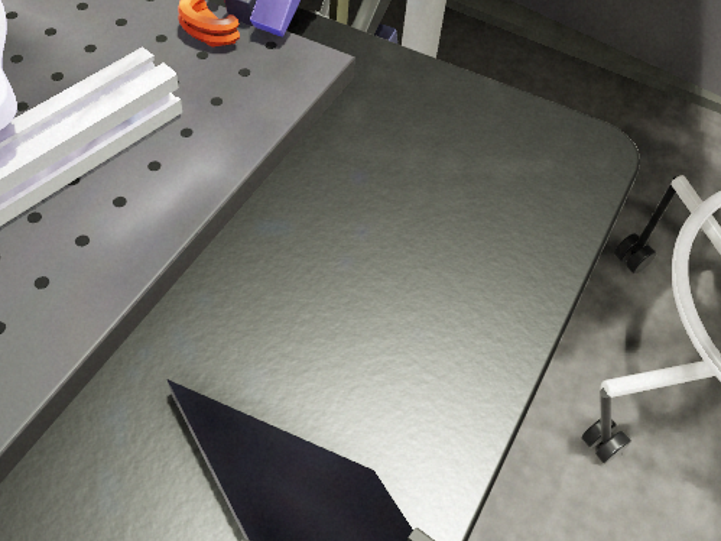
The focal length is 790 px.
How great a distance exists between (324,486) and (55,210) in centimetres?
17.0

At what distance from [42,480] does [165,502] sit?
0.152 feet

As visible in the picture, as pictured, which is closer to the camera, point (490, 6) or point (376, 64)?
point (376, 64)

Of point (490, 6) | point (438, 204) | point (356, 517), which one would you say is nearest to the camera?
point (356, 517)

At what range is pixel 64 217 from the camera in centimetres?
34.2

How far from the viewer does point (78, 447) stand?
29.9 centimetres

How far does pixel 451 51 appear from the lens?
1.880m

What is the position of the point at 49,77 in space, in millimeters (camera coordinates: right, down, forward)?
(-154, -96, 391)

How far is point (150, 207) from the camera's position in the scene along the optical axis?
0.348 meters

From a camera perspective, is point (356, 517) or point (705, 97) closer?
point (356, 517)

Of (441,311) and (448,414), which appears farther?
(441,311)

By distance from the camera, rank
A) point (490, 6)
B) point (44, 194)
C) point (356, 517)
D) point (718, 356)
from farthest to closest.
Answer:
point (490, 6) > point (718, 356) > point (44, 194) > point (356, 517)

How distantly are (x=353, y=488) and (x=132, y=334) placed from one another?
0.377ft

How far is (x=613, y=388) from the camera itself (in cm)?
109.7

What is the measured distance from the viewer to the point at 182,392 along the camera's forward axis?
0.300 metres

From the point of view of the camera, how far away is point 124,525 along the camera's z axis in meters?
0.283

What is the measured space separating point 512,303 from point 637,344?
1.179 m

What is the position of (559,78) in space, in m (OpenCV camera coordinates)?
(0.467, -0.449, 1.848)

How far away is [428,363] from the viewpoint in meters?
0.329

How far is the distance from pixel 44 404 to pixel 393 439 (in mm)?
133

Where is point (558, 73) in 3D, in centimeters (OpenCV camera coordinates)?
(46.7, -46.5, 186.0)

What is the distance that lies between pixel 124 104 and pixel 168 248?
6.8 cm

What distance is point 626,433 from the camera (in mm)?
1333
